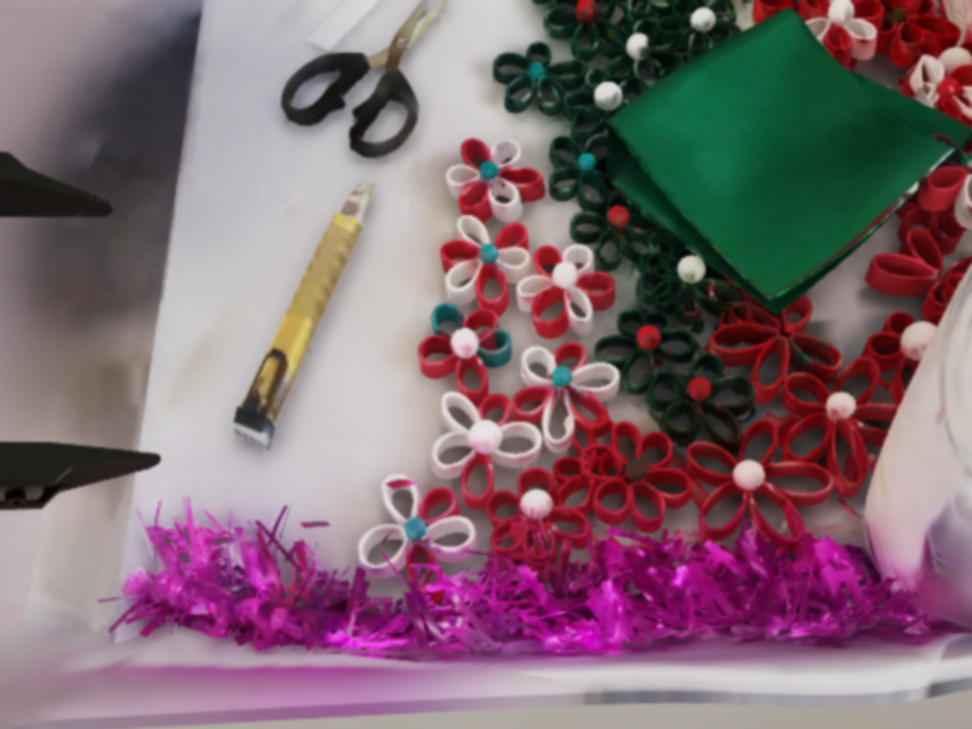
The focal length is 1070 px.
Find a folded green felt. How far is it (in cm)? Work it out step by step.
Position in the image: (793, 135)
Edge pixels: (698, 55), (869, 237)
Size in the image = √((869 − 698)² + (237 − 55)²) = 250 px
Actual size ≈ 12.6 cm
Depth = focal length × actual size ÷ size in the image = 1070 × 12.6 ÷ 250 = 53.9 cm
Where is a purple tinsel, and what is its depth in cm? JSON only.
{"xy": [762, 576], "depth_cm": 44.1}
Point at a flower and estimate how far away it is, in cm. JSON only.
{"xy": [484, 267], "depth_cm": 51.7}
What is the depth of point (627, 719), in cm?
44.3
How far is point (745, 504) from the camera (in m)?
0.470
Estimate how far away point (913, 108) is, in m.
0.533
